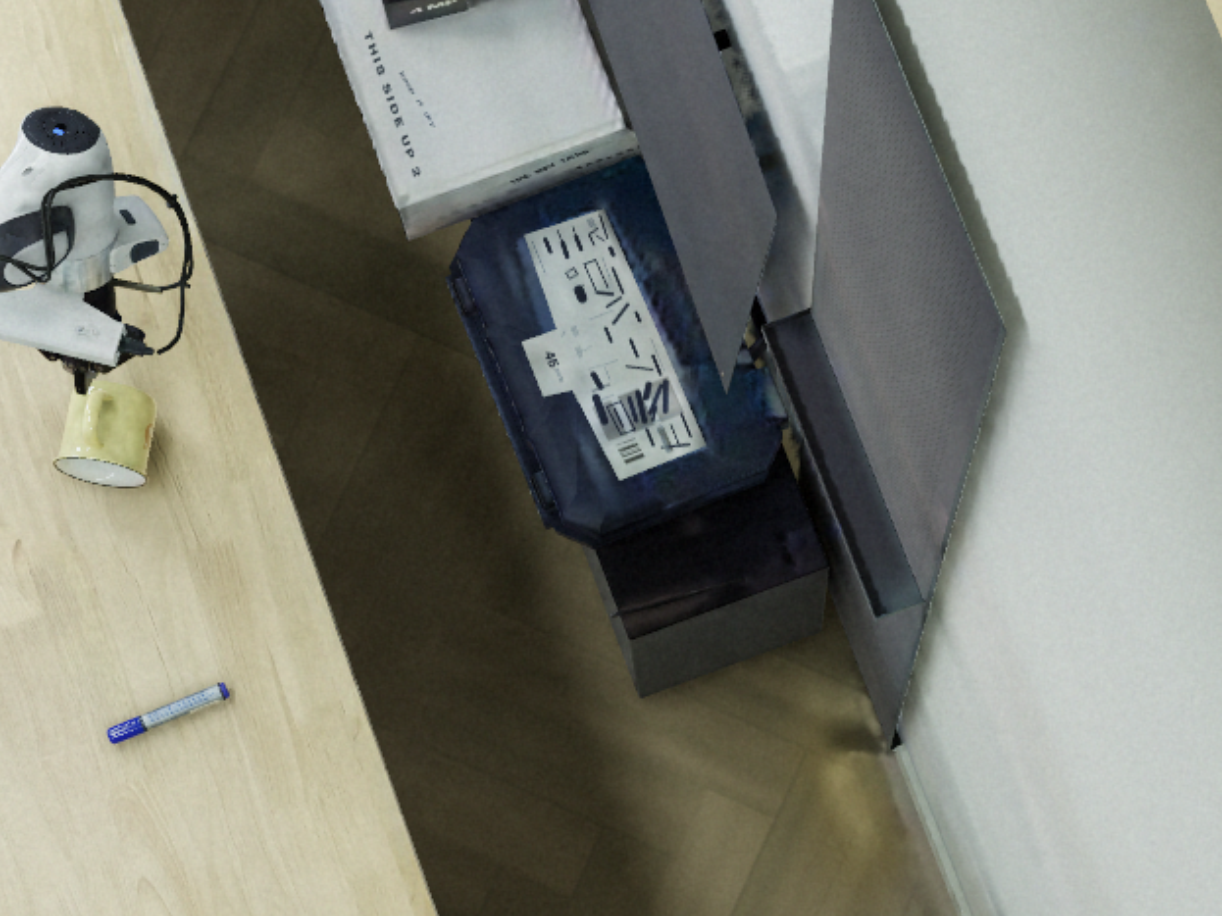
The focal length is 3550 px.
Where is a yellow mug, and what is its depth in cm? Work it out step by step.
Location: (116, 410)
Endpoints: (64, 426), (150, 440)
Span in the image = sqrt((150 - 64)**2 + (440 - 426)**2) = 87 px
Actual span ~ 8.6 cm
Distance from the camera = focal length * actual span / span in the image = 3550 * 8.6 / 87 = 350.9 cm
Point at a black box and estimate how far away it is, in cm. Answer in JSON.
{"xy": [722, 587], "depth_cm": 389.7}
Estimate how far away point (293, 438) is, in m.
4.33
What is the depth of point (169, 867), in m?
3.55
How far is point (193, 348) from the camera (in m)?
3.64
